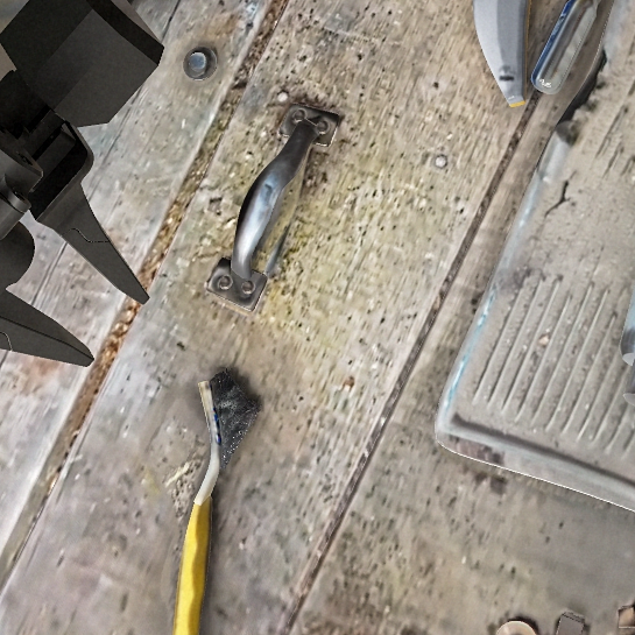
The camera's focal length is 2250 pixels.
### What's the camera depth reading for the metal pull handle @ <245, 291>?
A) 1.43 meters
B) 1.02 meters
B)

### Give the depth of the screwdriver @ <577, 8> relative to the camera.
A) 0.65 meters
B) 1.00 meters
B)

### Is the spot at pixel <269, 174> or the spot at pixel <66, 350> the nearer one?
A) the spot at pixel <269, 174>
B) the spot at pixel <66, 350>
B)

